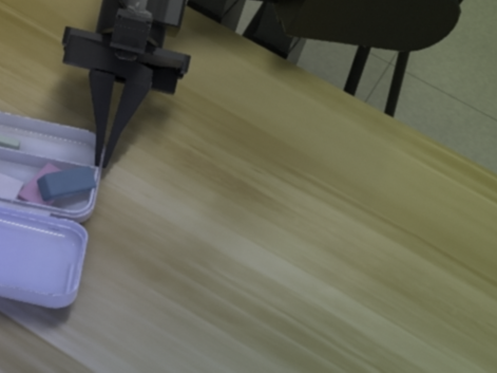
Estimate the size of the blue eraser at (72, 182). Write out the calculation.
Actual size ~ 4.5 cm
Opposite edges: (39, 189), (93, 178)
Apparent size = sqrt((93 - 39)**2 + (189 - 178)**2) = 55 px
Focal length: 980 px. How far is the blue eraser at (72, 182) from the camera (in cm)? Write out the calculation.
Distance from the camera = focal length * actual size / apparent size = 980 * 4.5 / 55 = 80.2 cm
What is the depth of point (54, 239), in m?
0.76
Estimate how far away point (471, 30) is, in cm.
230.4
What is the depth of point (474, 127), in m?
2.08
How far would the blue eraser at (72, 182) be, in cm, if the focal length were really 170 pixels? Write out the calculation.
Distance from the camera = focal length * actual size / apparent size = 170 * 4.5 / 55 = 13.9 cm
